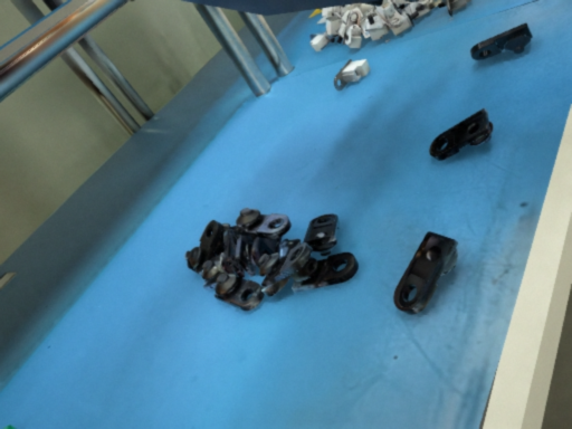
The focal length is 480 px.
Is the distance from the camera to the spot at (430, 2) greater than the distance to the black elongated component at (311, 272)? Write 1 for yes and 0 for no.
1
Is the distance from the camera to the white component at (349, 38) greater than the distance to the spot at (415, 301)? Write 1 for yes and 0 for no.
1
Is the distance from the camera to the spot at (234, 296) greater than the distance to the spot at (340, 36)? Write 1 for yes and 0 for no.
0
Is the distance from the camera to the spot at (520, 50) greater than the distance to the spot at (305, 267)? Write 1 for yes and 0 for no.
1
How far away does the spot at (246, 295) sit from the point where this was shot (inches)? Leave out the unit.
12.9
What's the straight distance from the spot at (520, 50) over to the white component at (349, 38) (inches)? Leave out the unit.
9.3
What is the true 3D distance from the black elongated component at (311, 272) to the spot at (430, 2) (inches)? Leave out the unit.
15.3
